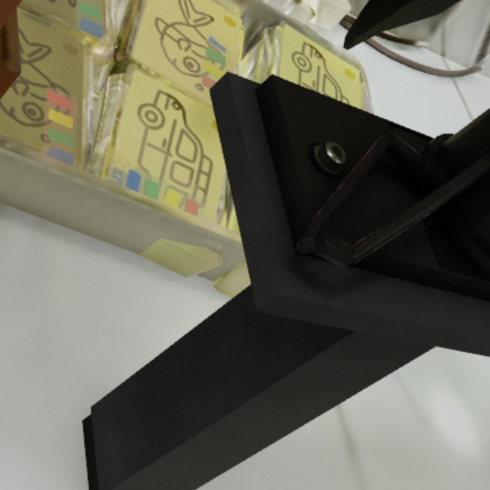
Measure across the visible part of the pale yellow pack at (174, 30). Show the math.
Real size ≈ 9.3 cm
Edges: (140, 8), (236, 70)
Size in the image = √((236 − 140)² + (70 − 8)²) = 114 px
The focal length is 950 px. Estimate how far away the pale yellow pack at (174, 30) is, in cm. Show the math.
Distance = focal length × real size / size in the image = 950 × 9.3 / 114 = 77.5 cm
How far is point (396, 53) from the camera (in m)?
1.088
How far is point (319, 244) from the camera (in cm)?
30.5
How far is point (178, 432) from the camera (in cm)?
47.4
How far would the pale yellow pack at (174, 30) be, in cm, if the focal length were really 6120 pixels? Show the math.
Distance = focal length × real size / size in the image = 6120 × 9.3 / 114 = 499.3 cm
